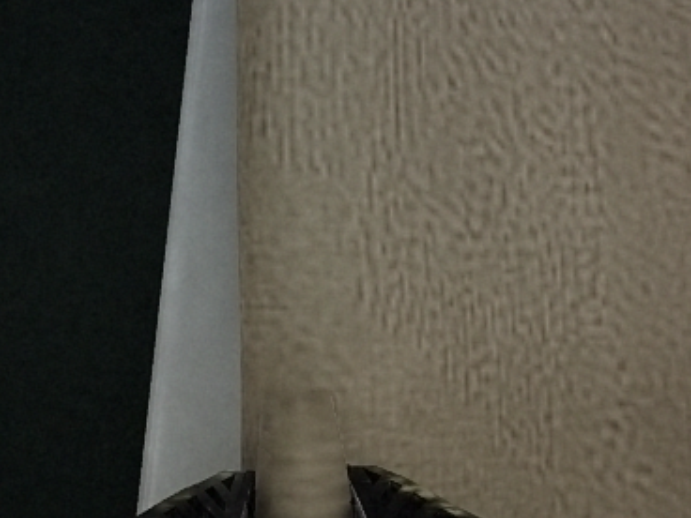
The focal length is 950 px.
Operator: Depth to pixel column 436, row 205, please. Answer in a sentence.
Robot: Pixel column 436, row 205 sits 13.4 centimeters from the camera.
Operator: Measure pixel column 464, row 100 to pixel column 261, row 265, straight line. Answer in a sentence.
Robot: Measured point to point, pixel column 464, row 100 and pixel column 261, row 265 are 4.1 centimeters apart.
Operator: Guess how far pixel column 261, row 265 is from the lens. Answer in a sentence.
Robot: The distance from the camera to pixel column 261, row 265 is 12.0 centimeters.
Operator: How far into the scene is pixel column 464, row 100, counting from the camera? Answer in a sentence.
Robot: Pixel column 464, row 100 appears at a camera distance of 13.8 centimeters.
Operator: Distance from camera to pixel column 399, row 273: does it exceed 16 centimeters? Write 1 for yes and 0 for no.
Robot: 0
Operator: Tell me by how much pixel column 122, row 92 is farther from the camera than pixel column 506, row 502. Answer in a sentence.
Robot: How much farther pixel column 122, row 92 is than pixel column 506, row 502 from the camera: 47.9 centimeters.
